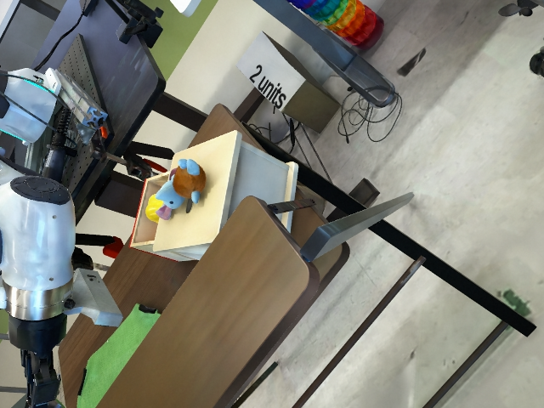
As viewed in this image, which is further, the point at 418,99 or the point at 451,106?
the point at 418,99

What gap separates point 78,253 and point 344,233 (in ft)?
2.555

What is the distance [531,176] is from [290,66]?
0.862 m

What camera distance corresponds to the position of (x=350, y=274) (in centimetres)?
147.1

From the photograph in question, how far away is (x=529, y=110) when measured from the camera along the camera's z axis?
1.224 meters

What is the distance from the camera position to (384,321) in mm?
1340

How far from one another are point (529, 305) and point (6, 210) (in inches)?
40.08

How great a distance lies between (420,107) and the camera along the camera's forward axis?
147.4 centimetres

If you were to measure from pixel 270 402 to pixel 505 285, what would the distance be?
0.790m

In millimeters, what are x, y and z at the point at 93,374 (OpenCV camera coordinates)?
(-324, 309, 928)

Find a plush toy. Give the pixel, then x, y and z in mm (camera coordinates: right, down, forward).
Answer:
[179,182], at (-116, -27, 640)

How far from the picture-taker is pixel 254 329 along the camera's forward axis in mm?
481

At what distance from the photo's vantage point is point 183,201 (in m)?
0.676

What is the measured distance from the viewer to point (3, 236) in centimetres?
64.4

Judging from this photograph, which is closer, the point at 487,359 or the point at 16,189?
the point at 16,189

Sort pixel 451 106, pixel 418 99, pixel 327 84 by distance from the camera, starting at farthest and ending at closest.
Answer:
pixel 327 84, pixel 418 99, pixel 451 106

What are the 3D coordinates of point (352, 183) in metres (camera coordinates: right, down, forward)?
(0.251, -0.065, 1.577)

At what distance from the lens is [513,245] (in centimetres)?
115.2
